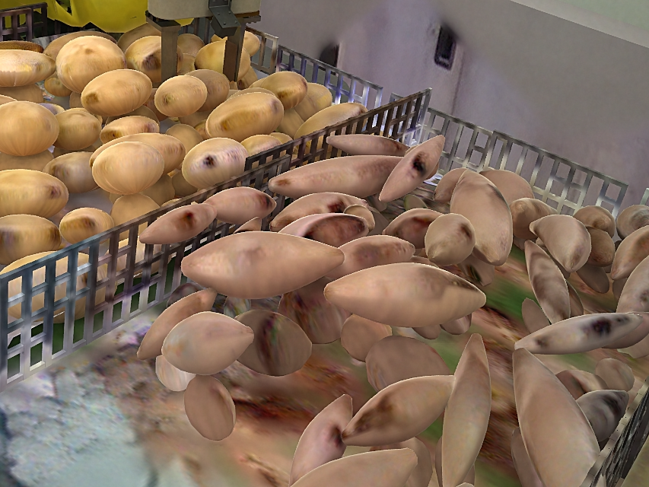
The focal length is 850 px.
viewer distance to the sweet potato located at [235, 270]:
68 cm
distance camera to the surface at [474, 72]:
201 cm
the surface at [516, 155] z distance from camera:
204 cm
estimated depth of the surface at [192, 258]:
69 cm
the surface at [316, 203] vs the surface at [217, 397] depth delta:
14 cm
the surface at [453, 128] to the sweet potato located at [235, 270] dist:
153 cm
the surface at [453, 128] z distance from camera:
212 cm
